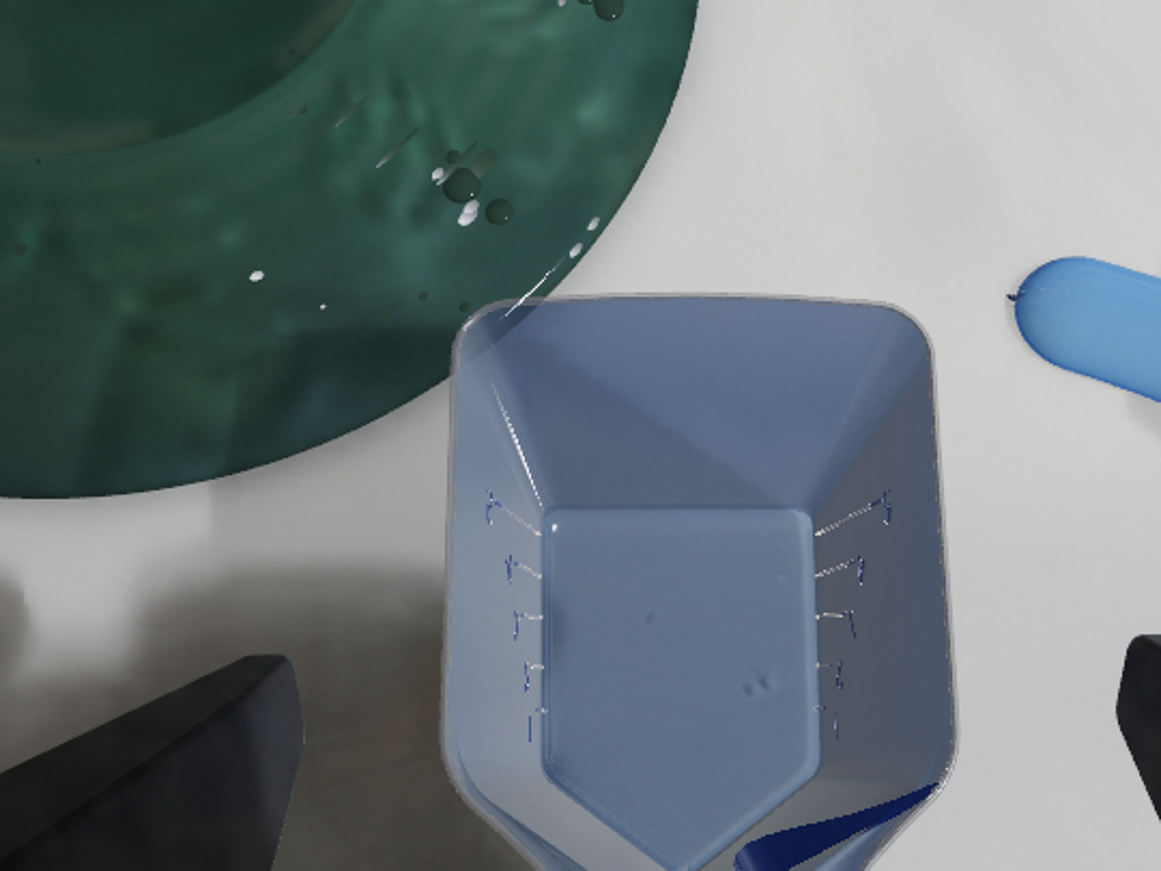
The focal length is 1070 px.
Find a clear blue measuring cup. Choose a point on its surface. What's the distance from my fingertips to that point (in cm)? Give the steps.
Where the fingertips would meet: pixel (718, 693), depth ≈ 11.2 cm
Clear blue measuring cup: pixel (628, 665), depth ≈ 20.1 cm
Forward = object depth − fingertip depth = 20.1 − 11.2 = 8.9 cm
Right of the fingertips ≈ -1.4 cm
Down from the fingertips ≈ 0.3 cm
Straight-line distance = √(forward² + right² + down²) = √(8.9² + (-1.4)² + 0.3²) = 9.0 cm
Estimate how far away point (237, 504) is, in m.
0.204
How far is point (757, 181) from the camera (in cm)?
22.1
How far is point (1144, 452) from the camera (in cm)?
21.4
